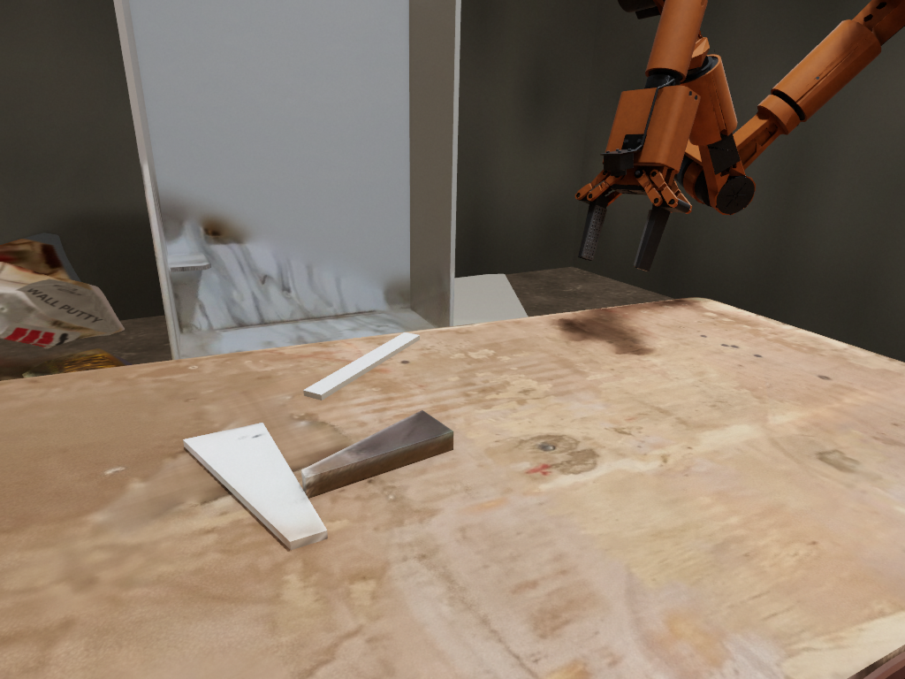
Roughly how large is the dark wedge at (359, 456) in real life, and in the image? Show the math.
Real size ~ 11.9 cm
Edges: (302, 476), (447, 426)
Size in pixels = sqrt((447 - 302)**2 + (476 - 426)**2) = 153 px
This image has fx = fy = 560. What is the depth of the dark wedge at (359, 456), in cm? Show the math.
Depth = focal length * real size / size in pixels = 560 * 11.9 / 153 = 43.6 cm
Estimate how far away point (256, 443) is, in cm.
43.7
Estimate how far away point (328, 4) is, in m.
1.847
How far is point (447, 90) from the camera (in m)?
1.759
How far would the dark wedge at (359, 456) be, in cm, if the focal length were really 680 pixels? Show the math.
Depth = focal length * real size / size in pixels = 680 * 11.9 / 153 = 52.9 cm
